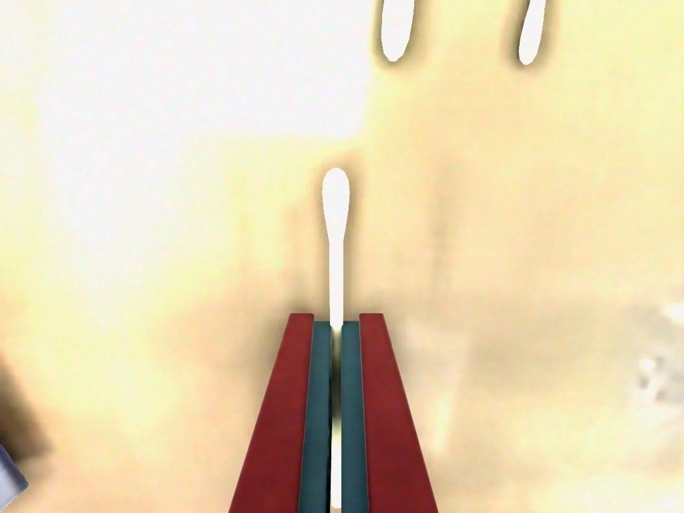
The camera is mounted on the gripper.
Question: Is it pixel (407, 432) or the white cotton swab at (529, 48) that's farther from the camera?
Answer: The white cotton swab at (529, 48).

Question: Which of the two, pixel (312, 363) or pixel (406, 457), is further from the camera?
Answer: Pixel (312, 363).

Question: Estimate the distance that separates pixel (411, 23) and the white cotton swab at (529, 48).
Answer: Approx. 0.019 metres.

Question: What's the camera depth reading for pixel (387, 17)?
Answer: Approx. 0.099 metres.

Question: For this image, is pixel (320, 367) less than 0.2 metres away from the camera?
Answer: Yes.

